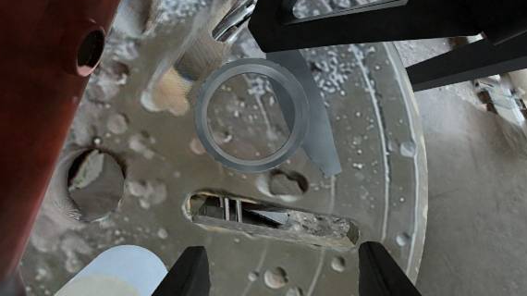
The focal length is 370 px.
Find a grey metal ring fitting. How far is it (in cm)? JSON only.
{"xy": [307, 119], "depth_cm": 12.8}
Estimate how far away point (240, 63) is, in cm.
12.8
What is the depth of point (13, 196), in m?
0.116
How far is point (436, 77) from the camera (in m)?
0.633
